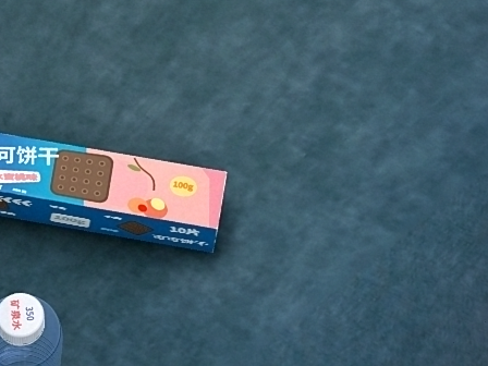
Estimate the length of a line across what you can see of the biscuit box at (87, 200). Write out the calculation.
Actual size ≈ 6.7 cm
Edges: (83, 229), (97, 149)
Size in the image = √((97 - 83)² + (229 - 149)²) = 81 px
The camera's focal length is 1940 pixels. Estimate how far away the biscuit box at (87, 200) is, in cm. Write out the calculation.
Depth = focal length × actual size / size in the image = 1940 × 6.7 / 81 = 160.5 cm
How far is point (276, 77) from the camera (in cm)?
162.0
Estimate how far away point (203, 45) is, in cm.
163.1
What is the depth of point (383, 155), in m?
1.591
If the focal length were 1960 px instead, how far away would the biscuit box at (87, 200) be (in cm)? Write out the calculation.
Depth = focal length × actual size / size in the image = 1960 × 6.7 / 81 = 162.1 cm
